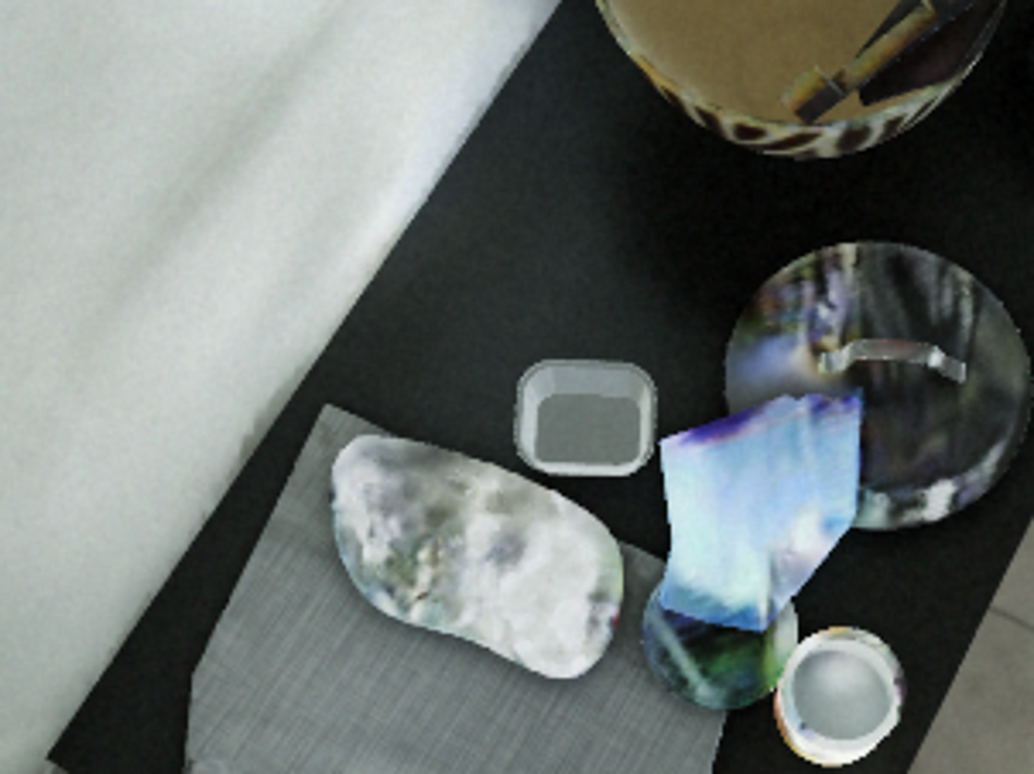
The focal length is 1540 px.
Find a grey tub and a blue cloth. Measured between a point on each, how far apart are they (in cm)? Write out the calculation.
Grey tub: at (594, 405), depth ≈ 109.5 cm
Blue cloth: at (730, 474), depth ≈ 105.7 cm
Offset across the image ≈ 10.9 cm
Depth offset = 109.5 - 105.7 = 3.8 cm
Straight-line distance = √(offset across the image² + depth offset²) = √(10.9² + 3.8²) = 11.5 cm
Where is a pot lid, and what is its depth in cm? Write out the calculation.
Location: (939, 364)
Edge pixels: (777, 274), (995, 479)
Span in pixels = √((995 - 777)² + (479 - 274)²) = 299 px
Physical span ≈ 21.5 cm
Depth = focal length · physical span / span in pixels = 1540 · 21.5 / 299 = 110.7 cm
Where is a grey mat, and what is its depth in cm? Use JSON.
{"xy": [402, 741], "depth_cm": 101.4}
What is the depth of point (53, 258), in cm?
76.7
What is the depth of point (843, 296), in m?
1.099
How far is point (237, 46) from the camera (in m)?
0.830
